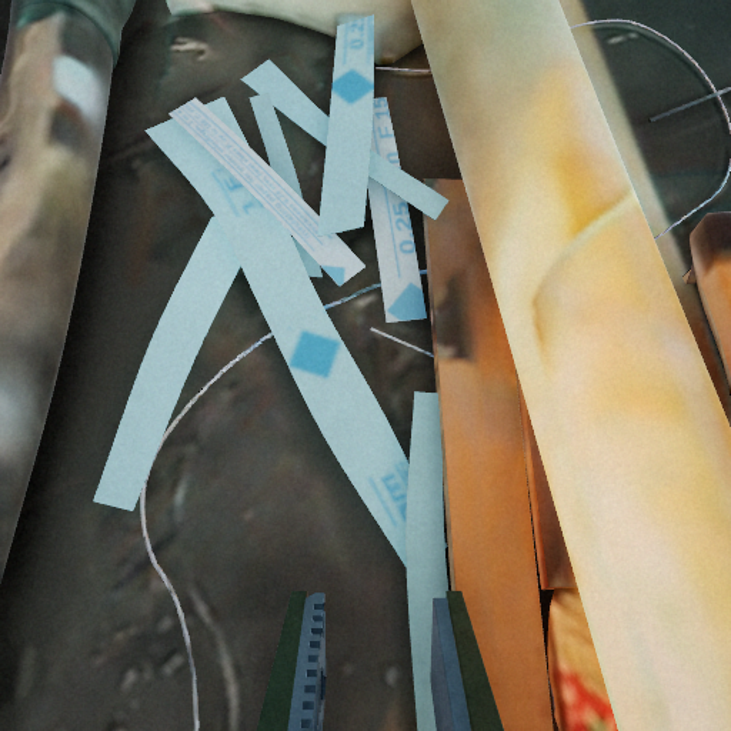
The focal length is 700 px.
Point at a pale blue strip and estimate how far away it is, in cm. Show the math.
Position in the image: (209, 271)
Edges: (107, 505), (225, 235)
Size in the image = √((225 - 107)² + (505 - 235)²) = 295 px
Actual size ≈ 9.4 cm
Distance = focal length × actual size / size in the image = 700 × 9.4 / 295 = 22.3 cm
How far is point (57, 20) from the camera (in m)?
0.226
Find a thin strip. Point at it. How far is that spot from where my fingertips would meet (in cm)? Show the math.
Where the fingertips would meet: pixel (376, 638), depth ≈ 15.7 cm
Thin strip: pixel (293, 94), depth ≈ 25.7 cm
Forward = object depth - fingertip depth = 25.7 - 15.7 = 10.0 cm
Right of the fingertips ≈ -2.9 cm
Down from the fingertips ≈ -16.2 cm
Straight-line distance = √(forward² + right² + down²) = √(10.0² + (-2.9)² + (-16.2)²) = 19.3 cm
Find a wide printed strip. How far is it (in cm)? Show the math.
Position in the image: (259, 234)
Edges: (279, 346), (329, 317)
Size in the image = √((329 - 279)² + (346 - 317)²) = 58 px
Actual size ≈ 1.9 cm
Distance = focal length × actual size / size in the image = 700 × 1.9 / 58 = 22.9 cm
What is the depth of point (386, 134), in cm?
25.0
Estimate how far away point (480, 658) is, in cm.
13.3
